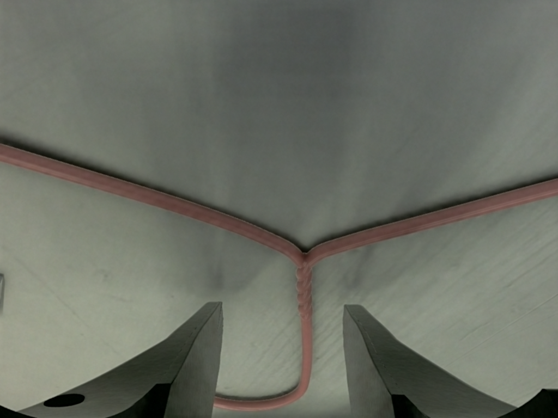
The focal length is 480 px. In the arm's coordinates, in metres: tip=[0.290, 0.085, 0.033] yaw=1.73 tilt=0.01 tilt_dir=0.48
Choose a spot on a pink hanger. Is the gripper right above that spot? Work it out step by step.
Pink hanger: pixel (12, 152)
Spot straight below the gripper: (281, 281)
Offset right in the image ≈ -0.062 m
Offset up in the image ≈ 0.057 m
Image right, in the arm's axes = (cos(yaw), sin(yaw)) = (cos(1.73), sin(1.73)) = (-0.159, 0.987)
Image up, in the arm's axes = (-sin(yaw), cos(yaw)) = (-0.987, -0.159)
Move = offset right × image right + offset up × image up = -0.062 × (-0.159, 0.987) + 0.057 × (-0.987, -0.159) = (-0.046, -0.070) m
Goal = tip + move = (0.290, 0.085) + (-0.046, -0.070) = (0.244, 0.015) m
Distance to move = √((-0.046)² + (-0.070)²) = 0.084 m
Lined up (within 0.02 m)? 0.084 ≥ 0.02, so no
